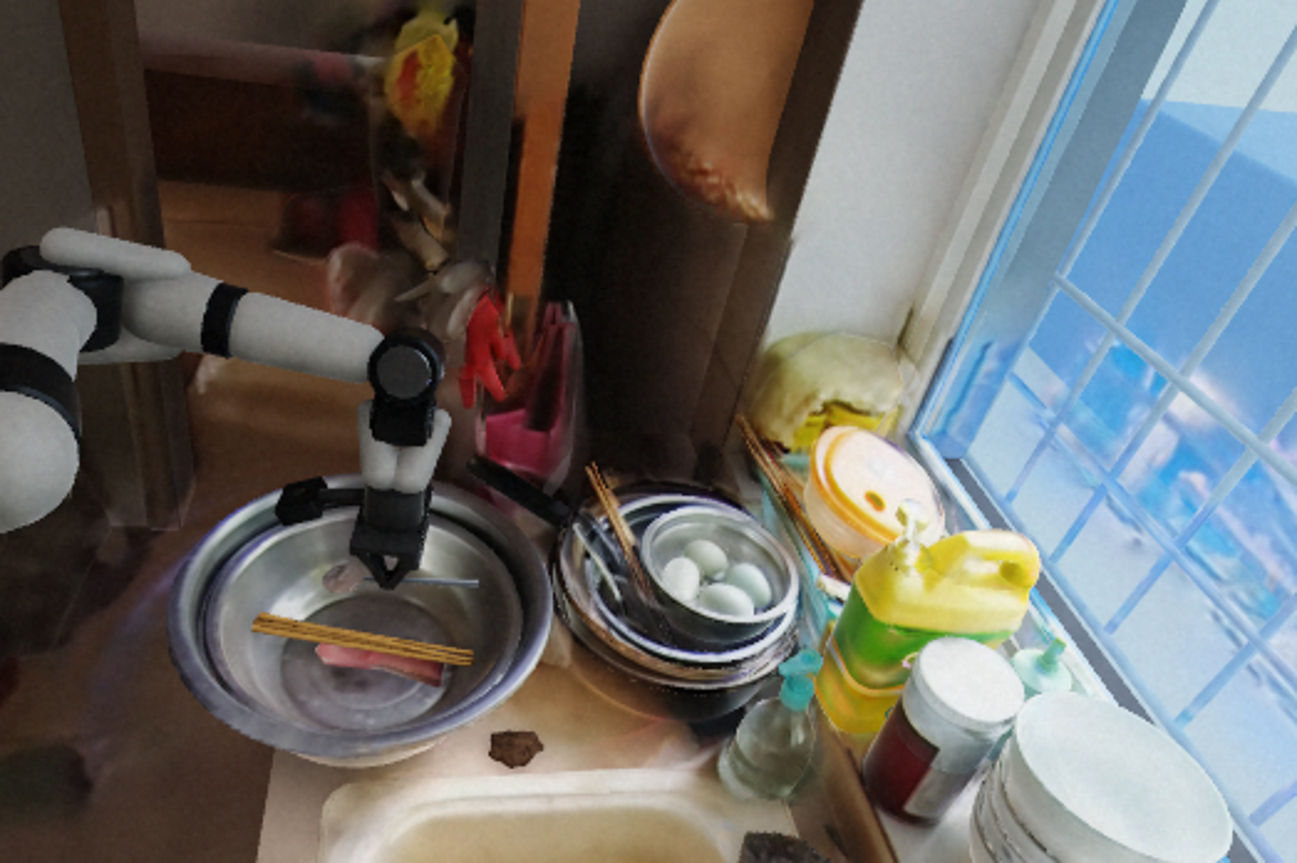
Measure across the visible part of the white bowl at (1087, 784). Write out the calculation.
Physical size ≈ 15.9 cm
Edges: (1006, 777), (1209, 777)
Size in pixels = 1209 - 1006 = 203 px
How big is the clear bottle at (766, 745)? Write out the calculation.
Physical size ≈ 7.2 cm
Edges: (736, 733), (808, 763)
Size in pixels = sqrt((808 - 736)^2 + (763 - 733)^2) = 78 px
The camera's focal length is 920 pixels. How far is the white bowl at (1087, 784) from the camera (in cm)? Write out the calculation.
Distance = focal length * physical size / size in pixels = 920 * 15.9 / 203 = 72.1 cm
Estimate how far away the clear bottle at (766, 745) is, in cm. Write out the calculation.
Distance = focal length * physical size / size in pixels = 920 * 7.2 / 78 = 84.9 cm
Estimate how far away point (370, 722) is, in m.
0.89
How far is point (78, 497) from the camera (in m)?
1.92
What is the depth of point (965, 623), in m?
0.81
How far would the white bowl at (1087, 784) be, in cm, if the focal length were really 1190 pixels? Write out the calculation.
Distance = focal length * physical size / size in pixels = 1190 * 15.9 / 203 = 93.2 cm
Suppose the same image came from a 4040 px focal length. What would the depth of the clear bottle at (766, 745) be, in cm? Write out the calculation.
Distance = focal length * physical size / size in pixels = 4040 * 7.2 / 78 = 372.9 cm
